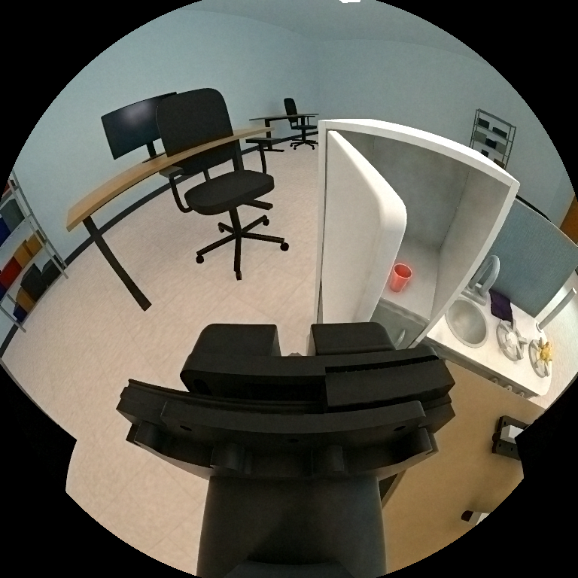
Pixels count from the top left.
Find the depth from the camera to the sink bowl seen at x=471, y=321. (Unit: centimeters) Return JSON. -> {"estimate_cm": 43.7}
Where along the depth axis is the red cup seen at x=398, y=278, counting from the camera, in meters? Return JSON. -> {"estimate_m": 0.383}
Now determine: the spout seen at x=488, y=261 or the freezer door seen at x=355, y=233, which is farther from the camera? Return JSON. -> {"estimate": "spout"}
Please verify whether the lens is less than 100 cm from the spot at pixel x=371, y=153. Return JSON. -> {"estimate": true}
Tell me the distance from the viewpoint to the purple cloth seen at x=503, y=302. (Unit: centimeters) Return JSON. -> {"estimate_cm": 41.3}
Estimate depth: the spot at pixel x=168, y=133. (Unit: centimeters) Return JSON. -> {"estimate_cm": 82.7}
